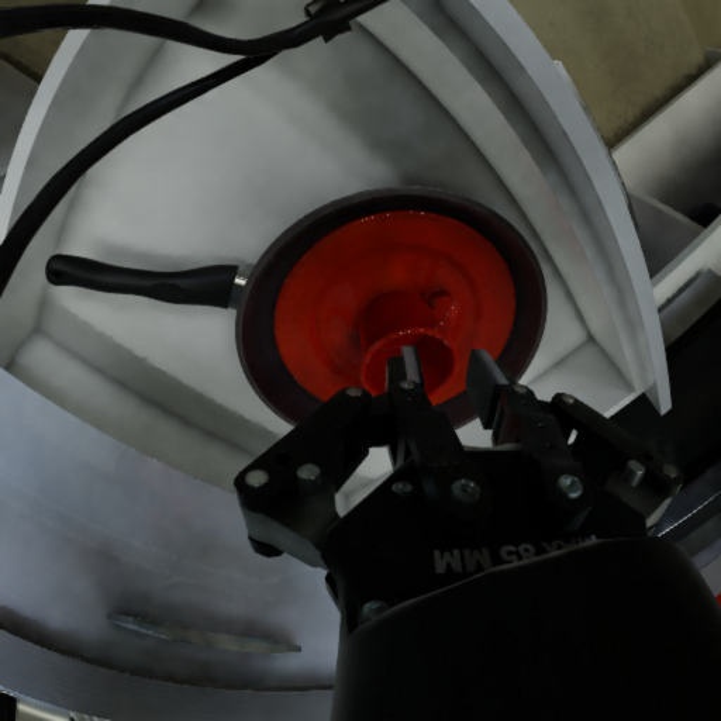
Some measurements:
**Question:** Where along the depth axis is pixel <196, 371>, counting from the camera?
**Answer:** 0.413 meters

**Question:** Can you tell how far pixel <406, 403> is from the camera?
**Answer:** 0.114 meters

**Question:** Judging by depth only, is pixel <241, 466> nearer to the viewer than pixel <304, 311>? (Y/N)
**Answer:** N

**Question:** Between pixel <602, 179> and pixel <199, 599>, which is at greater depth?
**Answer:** pixel <199, 599>

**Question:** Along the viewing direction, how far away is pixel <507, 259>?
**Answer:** 0.327 meters

